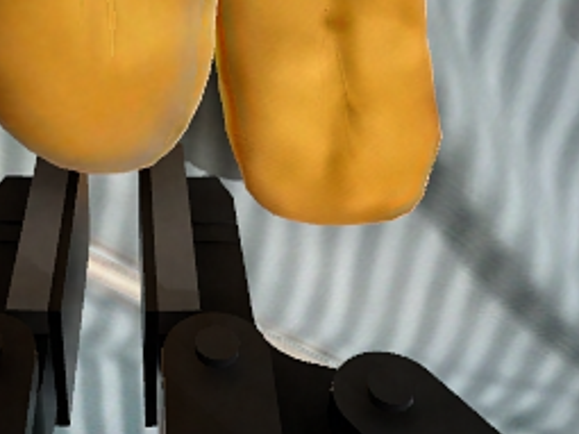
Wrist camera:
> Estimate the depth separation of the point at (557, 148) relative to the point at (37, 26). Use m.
Around 0.153 m deeper.
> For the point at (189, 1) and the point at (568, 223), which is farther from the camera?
It's the point at (568, 223).
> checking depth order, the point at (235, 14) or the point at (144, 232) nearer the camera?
The closer one is the point at (144, 232).
